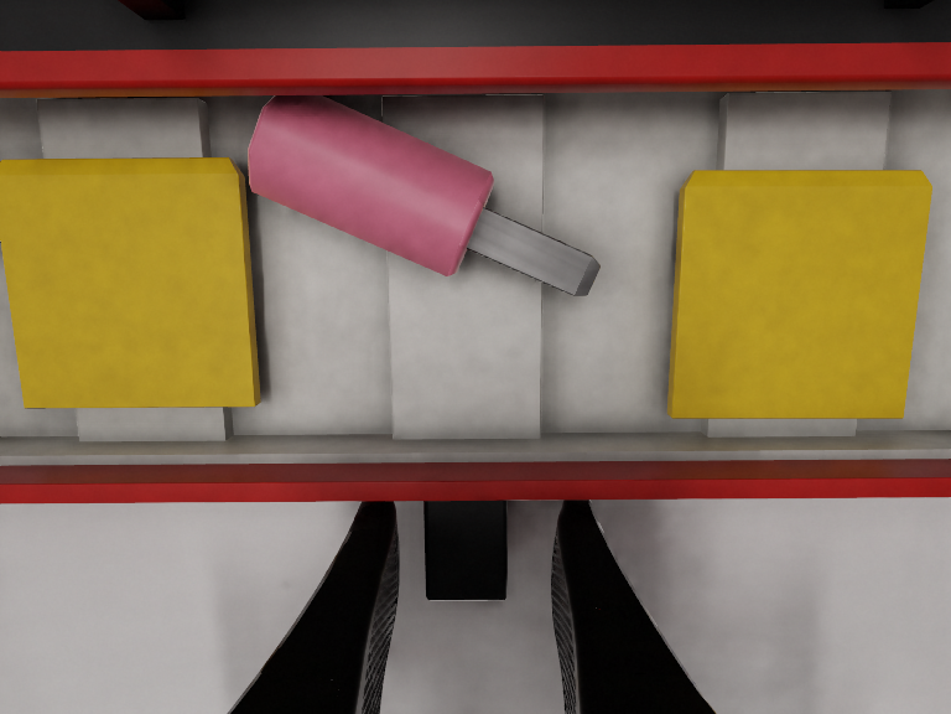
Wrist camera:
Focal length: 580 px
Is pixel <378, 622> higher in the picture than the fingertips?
no

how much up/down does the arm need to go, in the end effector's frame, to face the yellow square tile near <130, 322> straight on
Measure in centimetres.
up: 3.6

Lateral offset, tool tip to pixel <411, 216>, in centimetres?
left: 1.1

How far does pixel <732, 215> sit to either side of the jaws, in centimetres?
right: 5.0

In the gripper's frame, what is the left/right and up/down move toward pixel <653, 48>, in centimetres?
right: 2.6; up: 8.6

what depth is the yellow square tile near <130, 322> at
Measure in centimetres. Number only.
11.8

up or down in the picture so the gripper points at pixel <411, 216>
up

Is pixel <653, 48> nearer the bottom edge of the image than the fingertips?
no

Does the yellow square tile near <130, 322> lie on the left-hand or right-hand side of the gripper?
left

